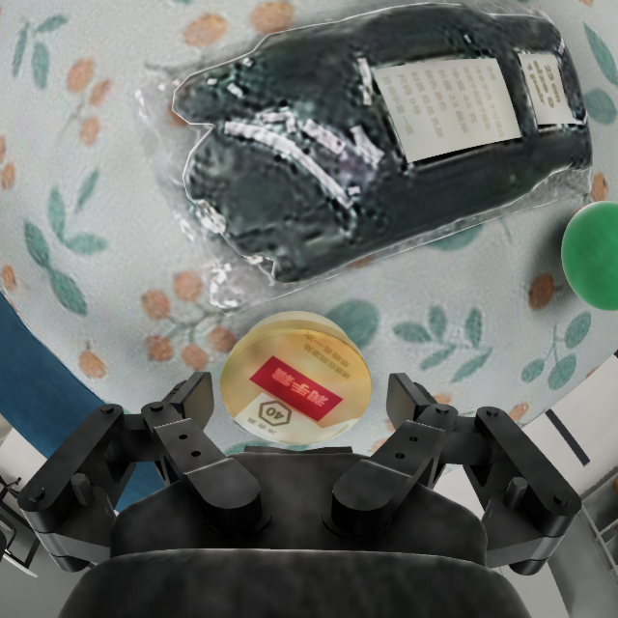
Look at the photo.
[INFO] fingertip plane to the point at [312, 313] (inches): 0.6
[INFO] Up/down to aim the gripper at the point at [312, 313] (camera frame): up
